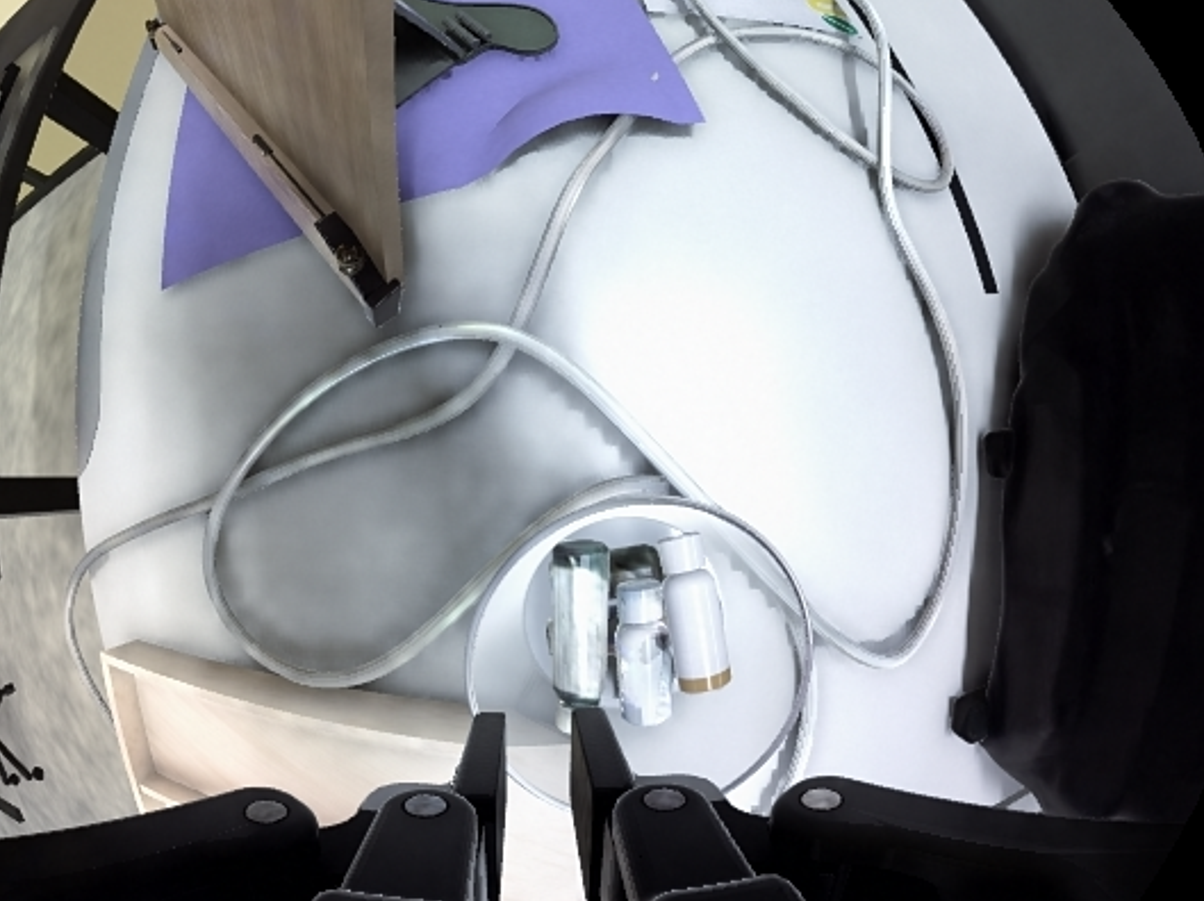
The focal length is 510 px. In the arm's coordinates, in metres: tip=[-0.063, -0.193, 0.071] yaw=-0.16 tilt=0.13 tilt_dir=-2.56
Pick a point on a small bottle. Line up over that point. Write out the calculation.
Small bottle: at (704, 613)
Going straight down, the gripper lands at: (558, 626)
Error right in the image: about 0.055 m
Error up in the image: about 0.005 m
Image right, in the arm's axes = (cos(yaw), sin(yaw)) = (cos(-0.16), sin(-0.16)) = (0.987, -0.159)
Image up, in the arm's axes = (-sin(yaw), cos(yaw)) = (0.159, 0.987)
Move = error right * image right + error up * image up = 0.055 * (0.987, -0.159) + 0.005 * (0.159, 0.987) = (0.055, -0.004) m
Target = tip + move = (-0.063, -0.193) + (0.055, -0.004) = (-0.008, -0.197) m
Length of the move = sqrt(0.055^2 + (-0.004)^2) = 0.055 m
Lined up before moving (within 0.02 m)? 0.055 >= 0.02, so no
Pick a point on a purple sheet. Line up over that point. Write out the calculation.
Purple sheet: at (549, 85)
Going straight down, the gripper lands at: (558, 626)
Error right in the image: about -0.004 m
Error up in the image: about 0.270 m
Image right, in the arm's axes = (cos(yaw), sin(yaw)) = (cos(-0.16), sin(-0.16)) = (0.987, -0.159)
Image up, in the arm's axes = (-sin(yaw), cos(yaw)) = (0.159, 0.987)
Move = error right * image right + error up * image up = -0.004 * (0.987, -0.159) + 0.270 * (0.159, 0.987) = (0.039, 0.267) m
Target = tip + move = (-0.063, -0.193) + (0.039, 0.267) = (-0.024, 0.074) m
Length of the move = sqrt(0.039^2 + 0.267^2) = 0.270 m
Lined up before moving (within 0.02 m)? 0.270 >= 0.02, so no
